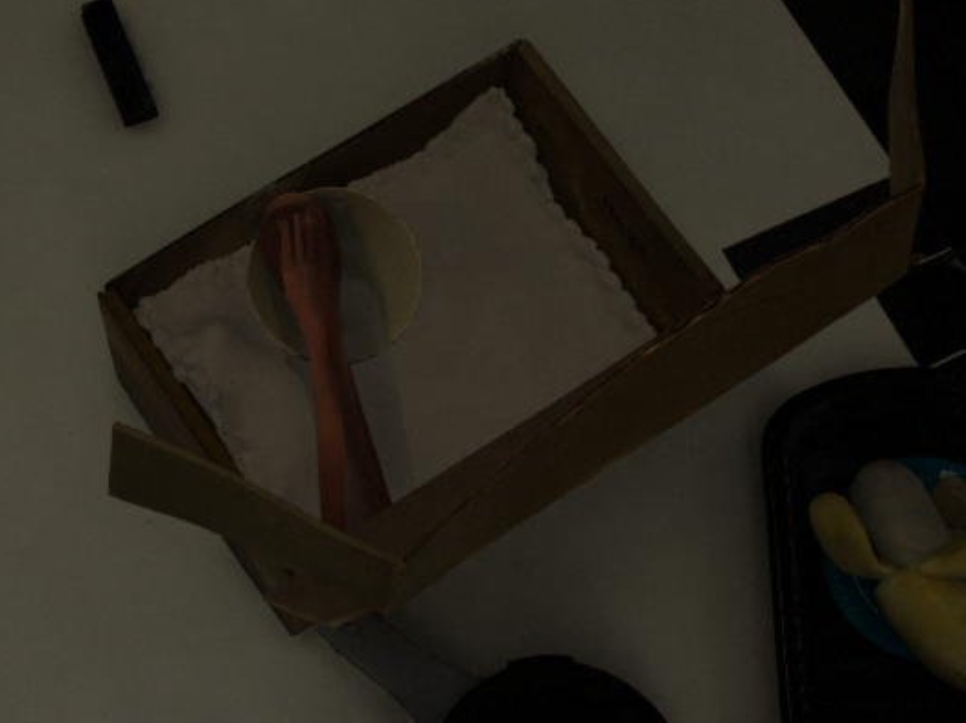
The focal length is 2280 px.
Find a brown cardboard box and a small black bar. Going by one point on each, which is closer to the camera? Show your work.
Brown cardboard box: pixel (381, 562), depth ≈ 75.9 cm
Small black bar: pixel (127, 91), depth ≈ 116.5 cm
Compare the depths: 75.9 < 116.5
Answer: brown cardboard box
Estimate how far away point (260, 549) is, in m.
0.81
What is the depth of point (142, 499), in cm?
81.1
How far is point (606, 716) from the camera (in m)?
1.02
